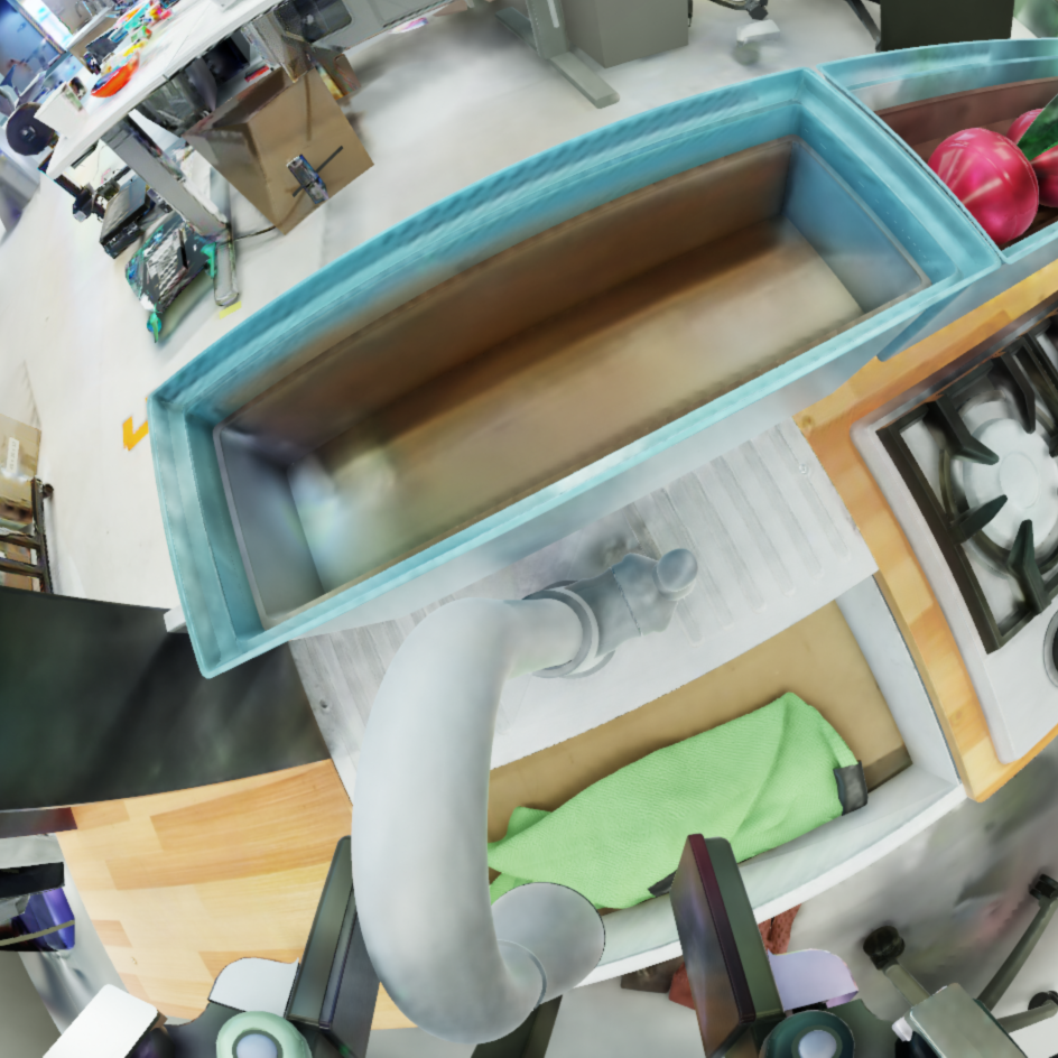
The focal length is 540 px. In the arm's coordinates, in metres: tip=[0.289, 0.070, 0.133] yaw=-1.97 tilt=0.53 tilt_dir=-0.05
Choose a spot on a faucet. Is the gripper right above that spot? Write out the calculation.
Faucet: pixel (448, 674)
Going straight down, the gripper lands at: (604, 710)
Error right in the image ≈ -0.010 m
Error up in the image ≈ 0.038 m
Image right, in the arm's axes = (cos(yaw), sin(yaw)) = (cos(-1.97), sin(-1.97)) = (-0.389, -0.921)
Image up, in the arm's axes = (-sin(yaw), cos(yaw)) = (0.921, -0.389)
Move = error right · image right + error up · image up = -0.010 · (-0.389, -0.921) + 0.038 · (0.921, -0.389) = (0.039, -0.006) m
New position = tip + move = (0.289, 0.070) + (0.039, -0.006) = (0.328, 0.064) m
Length of the move = √(0.039² + (-0.006)²) = 0.039 m
Lined up (within 0.02 m)? 0.039 ≥ 0.02, so no
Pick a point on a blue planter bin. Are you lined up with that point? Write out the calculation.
Blue planter bin: pixel (699, 271)
Going straight down, the gripper lands at: (604, 710)
Error right in the image ≈ 0.049 m
Error up in the image ≈ 0.174 m
Image right, in the arm's axes = (cos(yaw), sin(yaw)) = (cos(-1.97), sin(-1.97)) = (-0.389, -0.921)
Image up, in the arm's axes = (-sin(yaw), cos(yaw)) = (0.921, -0.389)
Move = error right · image right + error up · image up = 0.049 · (-0.389, -0.921) + 0.174 · (0.921, -0.389) = (0.141, -0.113) m
New position = tip + move = (0.289, 0.070) + (0.141, -0.113) = (0.430, -0.043) m
Length of the move = √(0.141² + (-0.113)²) = 0.181 m
Lined up (within 0.02 m)? 0.181 ≥ 0.02, so no
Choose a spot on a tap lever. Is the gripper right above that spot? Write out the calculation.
Tap lever: pixel (649, 601)
Going straight down, the gripper lands at: (604, 710)
Error right in the image ≈ 0.023 m
Error up in the image ≈ 0.054 m
Image right, in the arm's axes = (cos(yaw), sin(yaw)) = (cos(-1.97), sin(-1.97)) = (-0.389, -0.921)
Image up, in the arm's axes = (-sin(yaw), cos(yaw)) = (0.921, -0.389)
Move = error right · image right + error up · image up = 0.023 · (-0.389, -0.921) + 0.054 · (0.921, -0.389) = (0.041, -0.042) m
New position = tip + move = (0.289, 0.070) + (0.041, -0.042) = (0.330, 0.028) m
Length of the move = √(0.041² + (-0.042)²) = 0.059 m
Lined up (within 0.02 m)? 0.059 ≥ 0.02, so no
